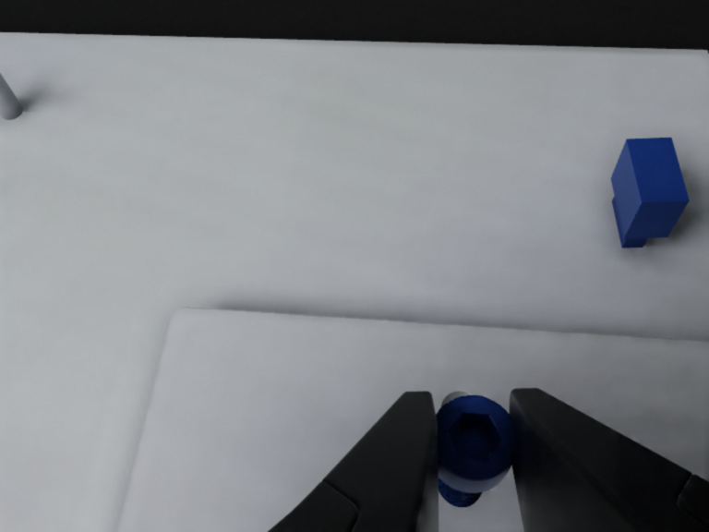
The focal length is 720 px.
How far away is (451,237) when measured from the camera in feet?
0.68

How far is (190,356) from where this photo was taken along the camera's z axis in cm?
18.0

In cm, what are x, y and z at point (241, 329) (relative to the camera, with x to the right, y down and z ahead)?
(-2.9, 1.6, 18.3)

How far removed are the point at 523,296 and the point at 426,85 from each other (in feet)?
0.27

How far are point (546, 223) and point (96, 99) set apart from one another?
0.15m

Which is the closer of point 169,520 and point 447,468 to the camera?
point 447,468

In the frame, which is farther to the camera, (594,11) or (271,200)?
(594,11)

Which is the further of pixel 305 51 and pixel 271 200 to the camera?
pixel 305 51

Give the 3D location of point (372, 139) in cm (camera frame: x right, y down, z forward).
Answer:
(0.6, -4.0, 22.8)

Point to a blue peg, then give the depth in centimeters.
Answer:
[661, 185], 18.2 centimeters

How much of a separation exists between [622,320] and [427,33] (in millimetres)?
127

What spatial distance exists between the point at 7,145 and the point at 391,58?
0.427 feet

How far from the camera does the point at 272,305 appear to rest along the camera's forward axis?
0.659 feet

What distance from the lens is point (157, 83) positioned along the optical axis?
246mm

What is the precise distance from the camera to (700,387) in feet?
0.55

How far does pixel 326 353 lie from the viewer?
0.18 meters

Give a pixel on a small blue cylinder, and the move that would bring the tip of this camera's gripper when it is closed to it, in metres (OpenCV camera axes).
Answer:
(482,461), offset (0.001, 0.004, -0.007)

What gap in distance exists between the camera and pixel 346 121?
233 mm

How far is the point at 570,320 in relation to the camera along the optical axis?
193mm
